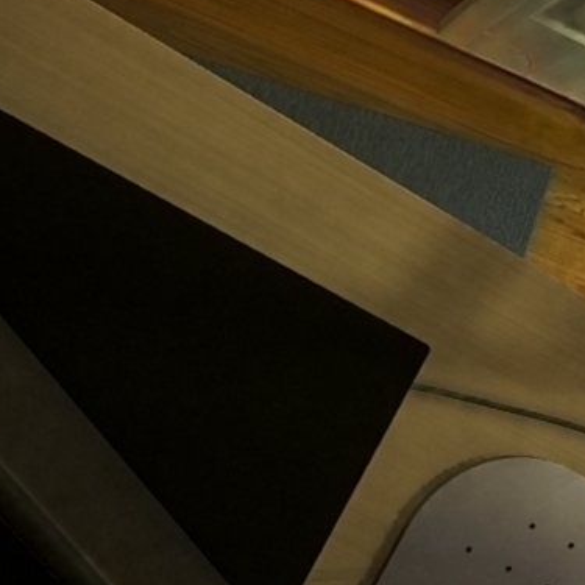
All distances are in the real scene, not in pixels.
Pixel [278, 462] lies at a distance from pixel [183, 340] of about 91 mm.
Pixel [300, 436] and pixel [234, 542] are 73 mm apart.
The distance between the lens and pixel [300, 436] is 352 mm.
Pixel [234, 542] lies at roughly 344 mm from the camera.
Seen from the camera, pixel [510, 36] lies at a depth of 1382 mm.
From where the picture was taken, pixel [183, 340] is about 334 mm away.
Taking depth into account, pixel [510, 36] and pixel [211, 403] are 1293 mm apart.
